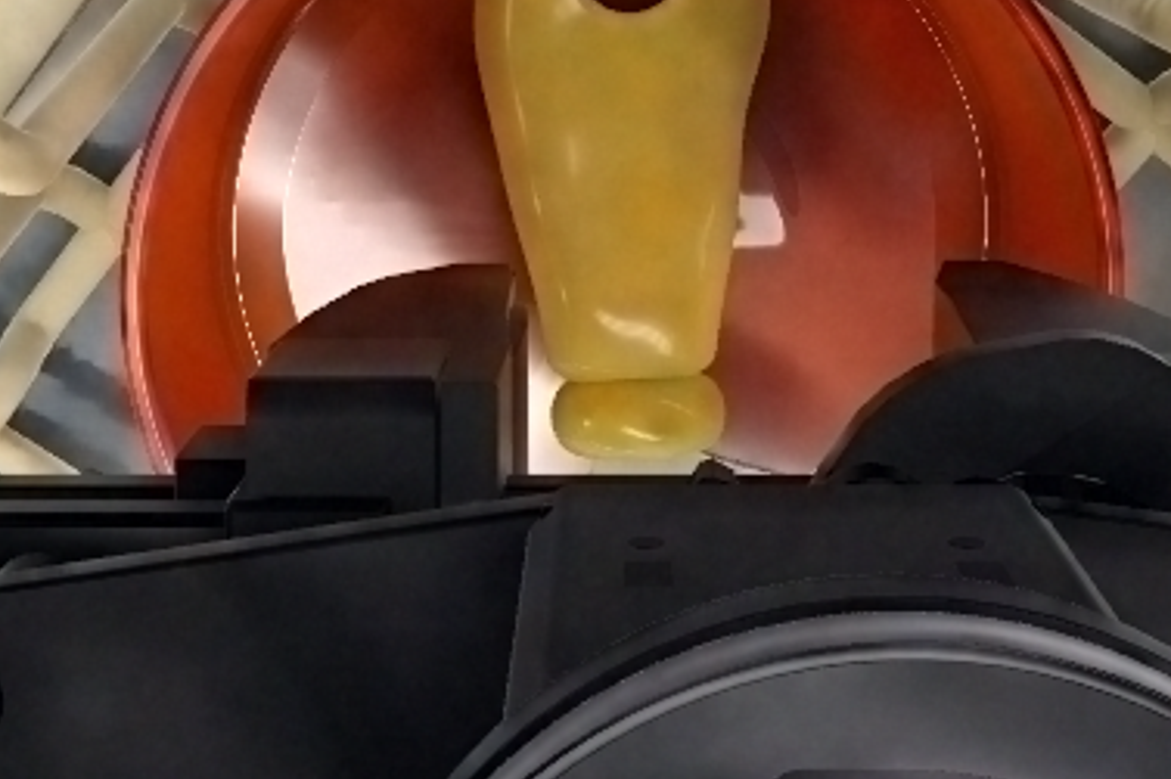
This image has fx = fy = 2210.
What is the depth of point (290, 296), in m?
0.221
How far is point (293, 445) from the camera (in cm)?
13.4
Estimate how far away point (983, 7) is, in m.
0.201
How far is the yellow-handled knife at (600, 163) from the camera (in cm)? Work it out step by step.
Actual size ≈ 2.2 cm
Edge pixels: (500, 167), (741, 159)
Size in the image = √((741 - 500)² + (167 - 159)²) = 241 px
Distance from the camera = focal length · actual size / size in the image = 2210 · 2.2 / 241 = 20.2 cm
